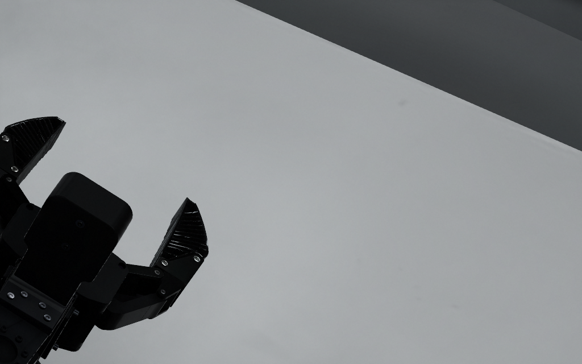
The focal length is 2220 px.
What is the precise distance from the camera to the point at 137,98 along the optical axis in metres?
1.96

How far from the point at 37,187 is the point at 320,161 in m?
0.25

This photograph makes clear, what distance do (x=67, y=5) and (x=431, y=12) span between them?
118.6 centimetres

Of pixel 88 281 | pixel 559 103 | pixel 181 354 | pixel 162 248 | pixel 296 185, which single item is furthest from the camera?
pixel 559 103

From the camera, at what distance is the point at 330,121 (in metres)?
1.96

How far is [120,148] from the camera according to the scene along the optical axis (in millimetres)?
1923

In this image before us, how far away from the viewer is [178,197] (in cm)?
189.0

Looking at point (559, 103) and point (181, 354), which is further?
point (559, 103)

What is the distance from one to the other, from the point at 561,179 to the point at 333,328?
0.876ft

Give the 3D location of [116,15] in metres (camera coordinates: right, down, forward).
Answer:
(-0.160, -0.153, 2.031)

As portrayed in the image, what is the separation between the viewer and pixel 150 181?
74.79 inches

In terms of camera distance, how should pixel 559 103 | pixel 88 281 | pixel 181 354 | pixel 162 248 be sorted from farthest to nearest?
1. pixel 559 103
2. pixel 181 354
3. pixel 162 248
4. pixel 88 281

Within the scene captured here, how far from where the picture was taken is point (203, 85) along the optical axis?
1.98 metres

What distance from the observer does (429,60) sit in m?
3.08

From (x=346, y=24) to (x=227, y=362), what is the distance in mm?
1394

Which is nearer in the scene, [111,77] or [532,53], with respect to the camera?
[111,77]

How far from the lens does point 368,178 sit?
1.92 m

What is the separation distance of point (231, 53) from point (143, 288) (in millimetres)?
587

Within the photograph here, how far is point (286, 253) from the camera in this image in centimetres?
185.7

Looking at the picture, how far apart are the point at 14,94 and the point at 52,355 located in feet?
0.95

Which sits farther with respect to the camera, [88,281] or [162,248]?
[162,248]

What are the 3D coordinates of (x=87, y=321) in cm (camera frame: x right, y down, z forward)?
(-12.9, 8.8, 140.6)

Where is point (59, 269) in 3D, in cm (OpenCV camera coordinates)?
(-13.8, 5.2, 132.3)
